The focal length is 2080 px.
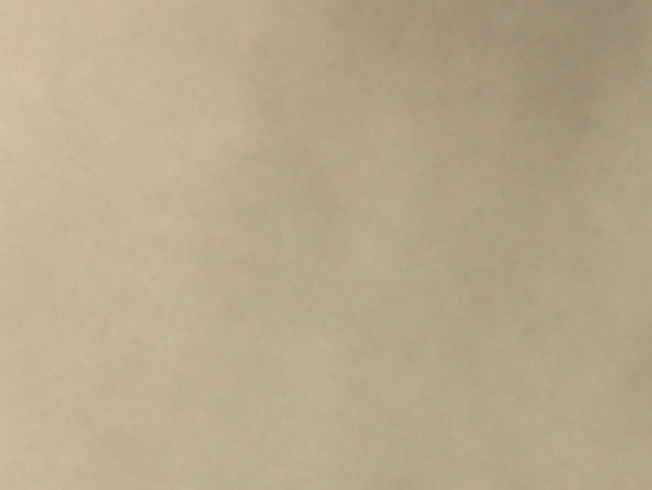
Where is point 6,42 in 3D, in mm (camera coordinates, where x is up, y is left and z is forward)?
(28, 44, 287)

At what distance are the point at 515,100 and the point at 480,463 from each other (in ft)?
0.169

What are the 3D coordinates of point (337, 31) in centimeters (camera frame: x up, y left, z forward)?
(2.9, -0.1, 28.7)

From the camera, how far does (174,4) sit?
289mm

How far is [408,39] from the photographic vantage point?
0.286 meters

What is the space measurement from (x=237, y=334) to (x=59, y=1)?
5.6 cm

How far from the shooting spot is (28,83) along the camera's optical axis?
0.285 meters

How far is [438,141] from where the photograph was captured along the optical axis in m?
0.280

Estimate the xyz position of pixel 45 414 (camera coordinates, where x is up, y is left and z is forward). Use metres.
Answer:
(-0.022, 0.036, 0.265)

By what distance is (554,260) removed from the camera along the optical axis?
273mm

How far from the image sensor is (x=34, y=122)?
28.2cm

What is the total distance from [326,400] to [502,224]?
0.034 m

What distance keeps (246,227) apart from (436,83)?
0.108ft

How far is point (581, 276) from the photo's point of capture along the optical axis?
0.272m

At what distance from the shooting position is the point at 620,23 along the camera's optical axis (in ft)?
0.941

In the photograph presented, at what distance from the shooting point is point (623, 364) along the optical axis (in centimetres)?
26.7
